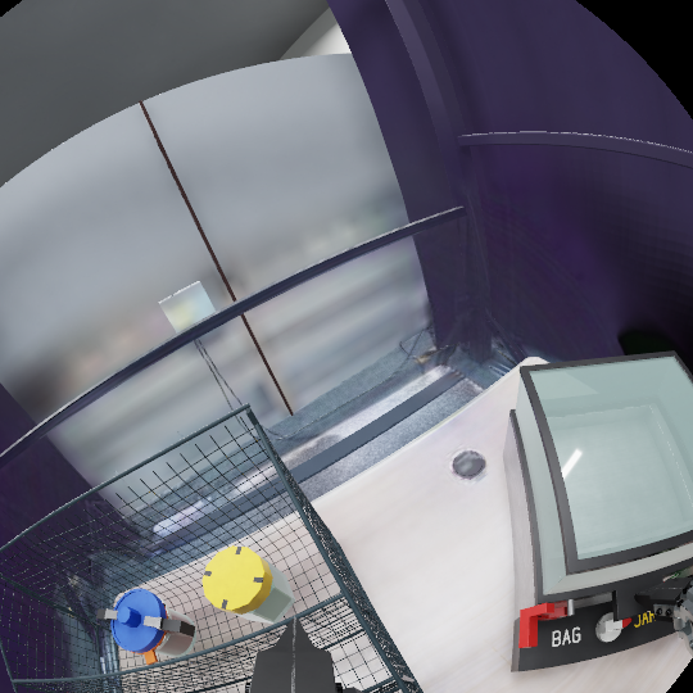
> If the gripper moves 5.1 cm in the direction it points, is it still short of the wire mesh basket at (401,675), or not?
No
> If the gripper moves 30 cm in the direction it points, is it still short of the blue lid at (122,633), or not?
No
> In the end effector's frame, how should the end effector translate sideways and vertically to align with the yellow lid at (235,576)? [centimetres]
5.3 to the left, 4.9 down
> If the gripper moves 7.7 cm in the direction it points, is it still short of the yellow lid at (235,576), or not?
Yes
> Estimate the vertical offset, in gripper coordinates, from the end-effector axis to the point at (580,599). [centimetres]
6.3 down
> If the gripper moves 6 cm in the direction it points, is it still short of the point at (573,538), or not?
No
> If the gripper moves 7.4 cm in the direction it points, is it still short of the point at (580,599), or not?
No
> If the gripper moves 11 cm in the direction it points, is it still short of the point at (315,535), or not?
No
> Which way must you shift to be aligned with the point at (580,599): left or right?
right
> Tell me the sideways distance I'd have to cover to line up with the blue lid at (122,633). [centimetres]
17.2 to the left
